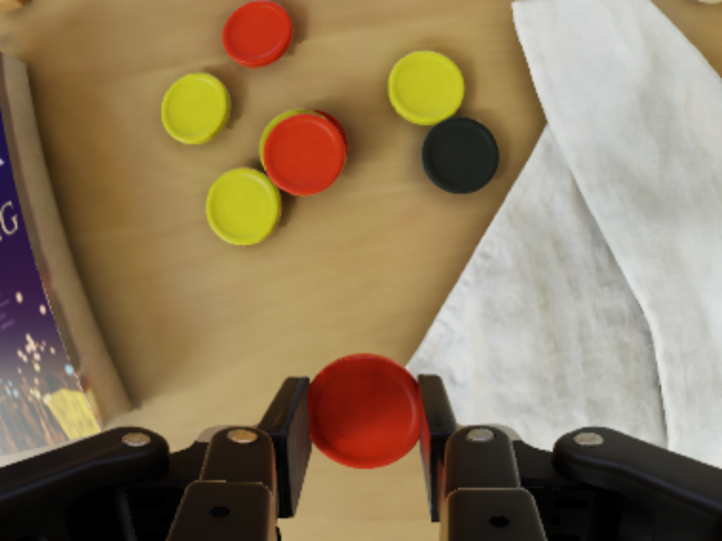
what depth is the white cloth at <646, 221> at
0.172m
what depth is the red disc at <350, 409> at
0.125m
What depth would a depth sensor at the camera report for the purple book at <4, 224>?
0.178m
Does the gap between the lens and the point at <380, 519> exceed 0.1m?
yes
Using depth, how far is the red disc at <350, 409> from the yellow disc at <198, 122>?
0.138m
